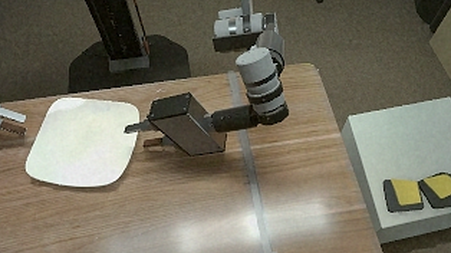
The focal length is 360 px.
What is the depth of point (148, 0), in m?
2.271
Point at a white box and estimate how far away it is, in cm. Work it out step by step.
Location: (435, 150)
Opposite edges: (395, 107), (439, 229)
Size in pixels = sqrt((439 - 395)**2 + (229 - 107)**2) = 130 px
Actual size ~ 54.6 cm
Distance = focal length * actual size / size in pixels = 360 * 54.6 / 130 = 151.2 cm
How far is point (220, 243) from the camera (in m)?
0.699
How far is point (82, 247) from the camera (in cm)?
68.8
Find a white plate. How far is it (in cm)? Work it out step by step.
Location: (65, 148)
Opposite edges: (36, 137), (133, 148)
Size in pixels = sqrt((133 - 36)**2 + (148 - 137)**2) = 98 px
Actual size ~ 21.4 cm
Distance = focal length * actual size / size in pixels = 360 * 21.4 / 98 = 78.6 cm
